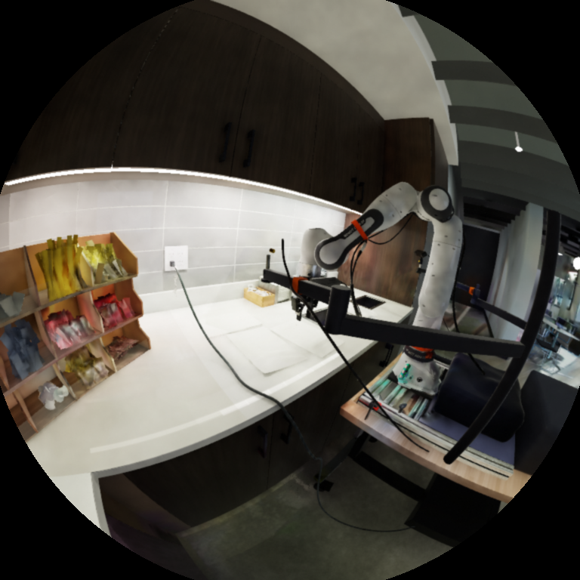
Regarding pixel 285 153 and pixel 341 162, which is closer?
pixel 285 153

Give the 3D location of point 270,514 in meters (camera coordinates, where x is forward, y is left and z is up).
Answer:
(0.630, 0.099, -1.151)

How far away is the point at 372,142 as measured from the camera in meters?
1.194

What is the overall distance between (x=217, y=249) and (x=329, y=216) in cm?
95.2

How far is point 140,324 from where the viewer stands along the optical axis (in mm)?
756

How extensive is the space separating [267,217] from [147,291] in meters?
0.791

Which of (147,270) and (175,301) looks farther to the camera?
(175,301)

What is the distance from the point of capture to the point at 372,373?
3.525 feet

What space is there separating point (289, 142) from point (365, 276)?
1222 millimetres

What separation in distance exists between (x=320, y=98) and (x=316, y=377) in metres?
1.304

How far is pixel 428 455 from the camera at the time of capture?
1.253 feet

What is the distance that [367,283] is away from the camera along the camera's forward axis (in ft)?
5.449

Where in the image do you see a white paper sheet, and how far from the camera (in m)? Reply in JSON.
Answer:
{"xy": [261, 350], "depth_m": 0.729}

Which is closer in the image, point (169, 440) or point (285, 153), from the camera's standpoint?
point (169, 440)

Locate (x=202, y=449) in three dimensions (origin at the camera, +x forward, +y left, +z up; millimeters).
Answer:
(372, 209, -383)

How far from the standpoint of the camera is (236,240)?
111.6 cm

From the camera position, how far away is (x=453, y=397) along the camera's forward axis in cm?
45.4

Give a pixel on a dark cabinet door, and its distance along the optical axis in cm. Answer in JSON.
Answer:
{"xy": [288, 119], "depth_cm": 71.9}

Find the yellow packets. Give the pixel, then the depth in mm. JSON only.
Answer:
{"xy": [57, 258], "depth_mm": 270}

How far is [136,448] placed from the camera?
26.7 centimetres
